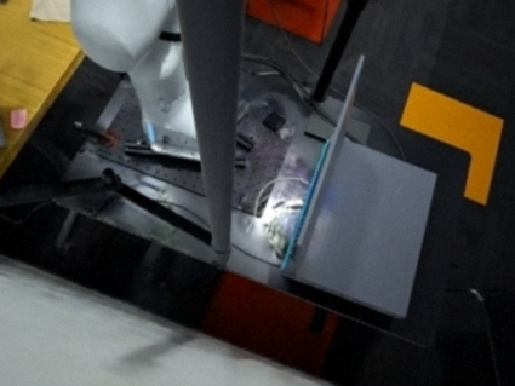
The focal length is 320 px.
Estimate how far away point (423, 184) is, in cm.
80.9
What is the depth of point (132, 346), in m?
0.552
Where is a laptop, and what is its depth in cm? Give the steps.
Position in the image: (365, 186)
Opposite edges: (320, 165), (431, 204)
Apparent size = sqrt((431 - 320)^2 + (204 - 165)^2) = 118 px
True size ≈ 29.1 cm
Distance = focal length * true size / apparent size = 320 * 29.1 / 118 = 78.9 cm
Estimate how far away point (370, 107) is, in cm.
191.9
